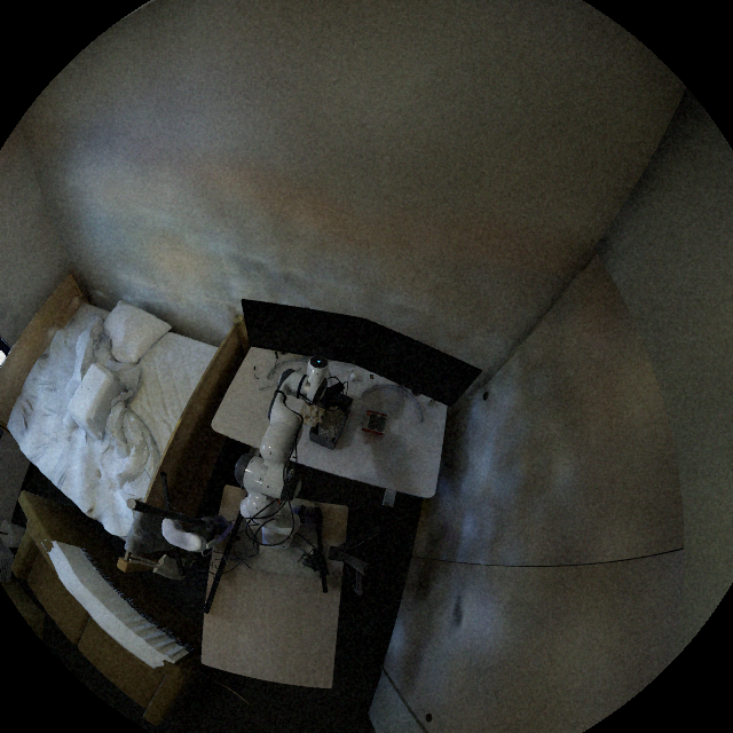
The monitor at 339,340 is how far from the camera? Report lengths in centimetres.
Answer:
151.1
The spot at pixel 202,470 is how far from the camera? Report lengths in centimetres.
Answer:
164.8
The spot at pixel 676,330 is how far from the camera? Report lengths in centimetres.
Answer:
45.8
